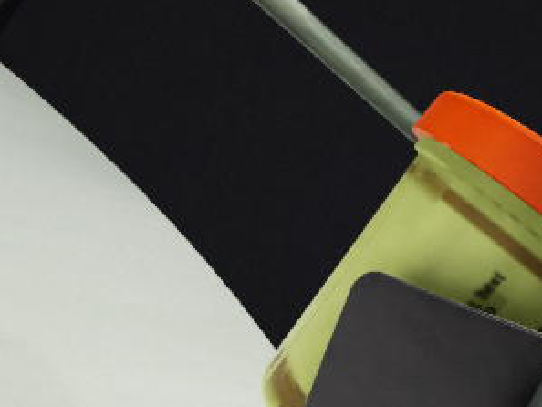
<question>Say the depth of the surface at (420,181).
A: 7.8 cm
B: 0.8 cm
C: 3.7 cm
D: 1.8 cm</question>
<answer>A</answer>
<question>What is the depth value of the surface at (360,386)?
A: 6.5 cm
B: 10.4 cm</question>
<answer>A</answer>
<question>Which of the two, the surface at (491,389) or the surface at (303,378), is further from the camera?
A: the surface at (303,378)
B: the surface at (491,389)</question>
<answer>A</answer>
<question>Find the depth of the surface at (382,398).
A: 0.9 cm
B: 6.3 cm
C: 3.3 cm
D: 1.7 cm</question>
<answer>B</answer>
